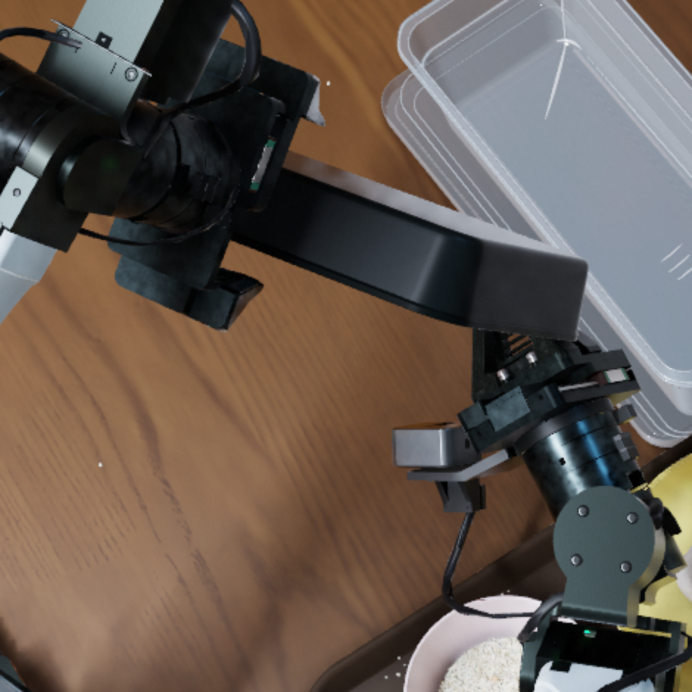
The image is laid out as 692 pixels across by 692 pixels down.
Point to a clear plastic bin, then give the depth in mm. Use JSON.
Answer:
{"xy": [632, 158], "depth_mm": 1690}

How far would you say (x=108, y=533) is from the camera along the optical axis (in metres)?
1.651

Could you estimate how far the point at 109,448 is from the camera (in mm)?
1676

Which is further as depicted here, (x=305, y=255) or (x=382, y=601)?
(x=382, y=601)

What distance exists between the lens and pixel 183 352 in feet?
5.560

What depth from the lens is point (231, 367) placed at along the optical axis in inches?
66.32

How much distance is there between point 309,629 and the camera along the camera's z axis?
1.602 meters

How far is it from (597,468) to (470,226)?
0.515 ft

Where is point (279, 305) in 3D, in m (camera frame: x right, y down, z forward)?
(-0.044, -0.027, 1.697)

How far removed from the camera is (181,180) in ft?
4.064

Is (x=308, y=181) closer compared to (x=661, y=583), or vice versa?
(x=308, y=181)

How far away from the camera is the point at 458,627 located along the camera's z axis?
1.548m

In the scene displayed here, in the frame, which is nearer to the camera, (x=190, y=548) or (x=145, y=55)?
(x=145, y=55)

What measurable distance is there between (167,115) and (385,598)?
0.474 metres

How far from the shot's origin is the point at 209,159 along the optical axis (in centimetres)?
125.3

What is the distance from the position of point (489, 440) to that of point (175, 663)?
29.1cm

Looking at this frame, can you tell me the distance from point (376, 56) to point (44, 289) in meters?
0.276

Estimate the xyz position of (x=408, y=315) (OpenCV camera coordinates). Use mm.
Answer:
(41, -20, 1678)
